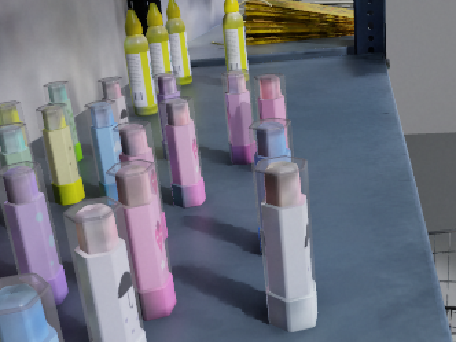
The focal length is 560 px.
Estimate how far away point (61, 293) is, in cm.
29.6
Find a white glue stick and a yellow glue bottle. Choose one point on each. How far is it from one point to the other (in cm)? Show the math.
White glue stick: pixel (122, 333), depth ≈ 22.3 cm
Yellow glue bottle: pixel (230, 44), depth ≈ 74.7 cm
Difference across the image ≈ 23.2 cm
Depth difference = 74.7 - 22.3 = 52.4 cm
Distance = √(difference across the image² + depth difference²) = √(23.2² + 52.4²) = 57.3 cm
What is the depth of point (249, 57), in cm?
93.9
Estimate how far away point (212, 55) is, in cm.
98.7
